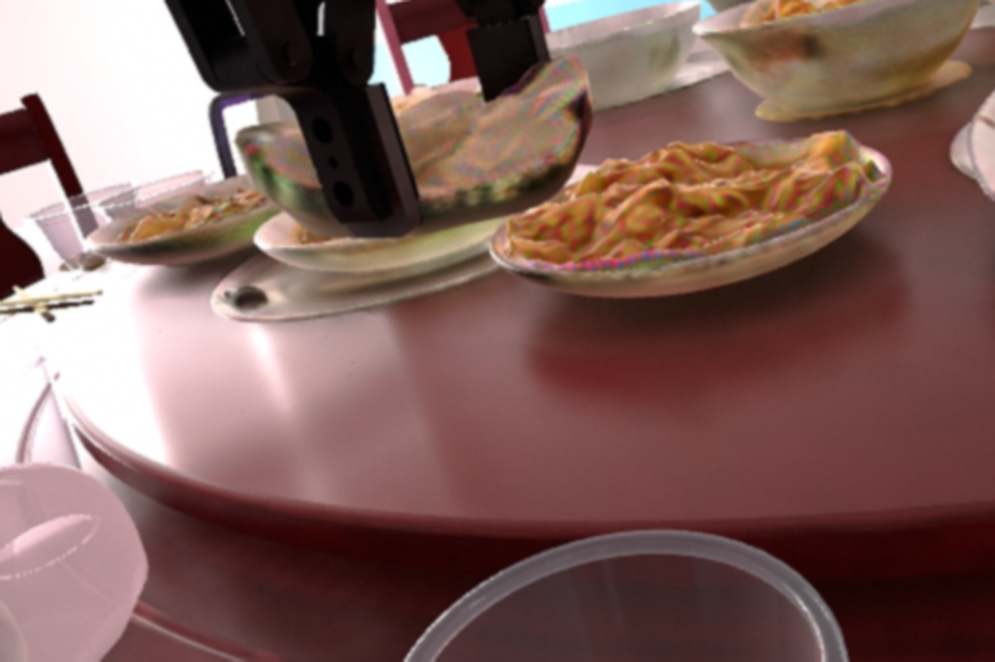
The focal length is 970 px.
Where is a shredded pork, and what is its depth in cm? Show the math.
Location: (701, 219)
Edges: (505, 236), (873, 163)
Span in the image = √((873 - 505)² + (236 - 163)²) = 375 px
Actual span ≈ 17.0 cm
Depth = focal length × actual span / span in the image = 970 × 17.0 / 375 = 44.0 cm
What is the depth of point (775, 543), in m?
0.241
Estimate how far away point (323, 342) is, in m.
0.470
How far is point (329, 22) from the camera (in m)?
0.218
